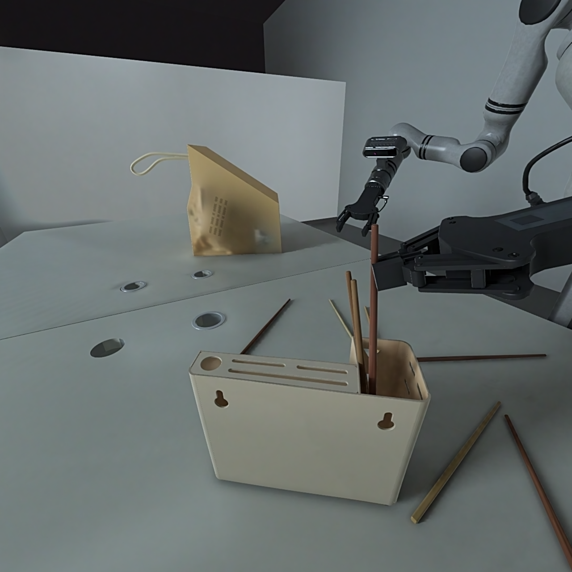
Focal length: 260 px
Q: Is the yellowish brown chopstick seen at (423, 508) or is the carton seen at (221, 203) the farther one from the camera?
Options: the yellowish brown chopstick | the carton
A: the carton
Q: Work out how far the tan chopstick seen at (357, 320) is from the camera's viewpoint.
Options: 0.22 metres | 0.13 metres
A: 0.22 metres
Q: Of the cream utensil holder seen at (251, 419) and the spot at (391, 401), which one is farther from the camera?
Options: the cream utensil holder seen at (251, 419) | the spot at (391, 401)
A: the cream utensil holder seen at (251, 419)
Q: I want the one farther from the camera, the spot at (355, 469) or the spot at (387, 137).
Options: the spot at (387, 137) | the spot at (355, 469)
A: the spot at (387, 137)
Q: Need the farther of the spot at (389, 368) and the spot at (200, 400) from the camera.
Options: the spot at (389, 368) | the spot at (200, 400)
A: the spot at (389, 368)
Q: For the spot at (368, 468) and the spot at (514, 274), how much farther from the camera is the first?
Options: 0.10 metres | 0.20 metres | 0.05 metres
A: 0.10 metres
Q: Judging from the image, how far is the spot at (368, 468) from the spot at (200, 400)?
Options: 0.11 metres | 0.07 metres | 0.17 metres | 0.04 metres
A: 0.17 metres
